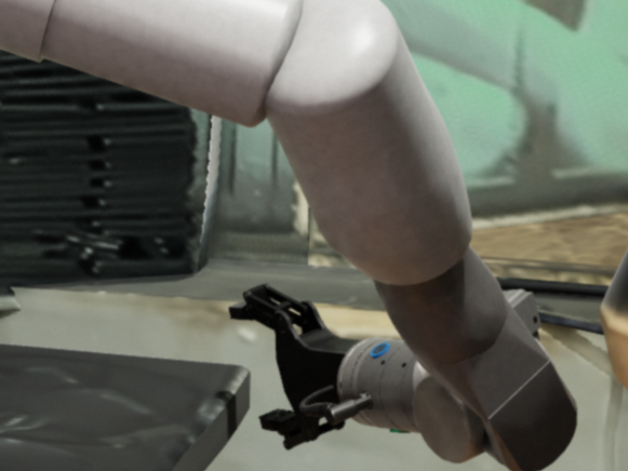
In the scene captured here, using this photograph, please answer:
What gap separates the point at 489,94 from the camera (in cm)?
347.1

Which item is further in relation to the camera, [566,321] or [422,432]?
[566,321]

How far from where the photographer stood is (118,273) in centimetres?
336.3

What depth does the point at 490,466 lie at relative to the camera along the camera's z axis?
130.61 inches

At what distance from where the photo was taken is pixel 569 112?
351.9 cm

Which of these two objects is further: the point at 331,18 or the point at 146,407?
the point at 146,407

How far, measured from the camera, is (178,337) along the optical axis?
3.32 m

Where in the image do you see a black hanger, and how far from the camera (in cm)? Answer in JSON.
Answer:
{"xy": [511, 283], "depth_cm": 334.9}

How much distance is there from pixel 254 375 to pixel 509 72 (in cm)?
39.8

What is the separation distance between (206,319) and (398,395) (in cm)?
103.0

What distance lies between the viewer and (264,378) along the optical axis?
3323 mm

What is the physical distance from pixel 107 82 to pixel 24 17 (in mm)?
1341

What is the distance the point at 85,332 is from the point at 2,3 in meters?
1.37

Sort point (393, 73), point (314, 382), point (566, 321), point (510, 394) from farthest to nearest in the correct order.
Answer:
1. point (566, 321)
2. point (314, 382)
3. point (510, 394)
4. point (393, 73)

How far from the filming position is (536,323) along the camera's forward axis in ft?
8.00

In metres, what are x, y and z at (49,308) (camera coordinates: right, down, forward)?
(-0.240, 0.066, 3.332)

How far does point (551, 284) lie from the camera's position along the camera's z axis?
3344mm

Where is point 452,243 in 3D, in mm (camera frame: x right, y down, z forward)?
(79, 5, 2101)
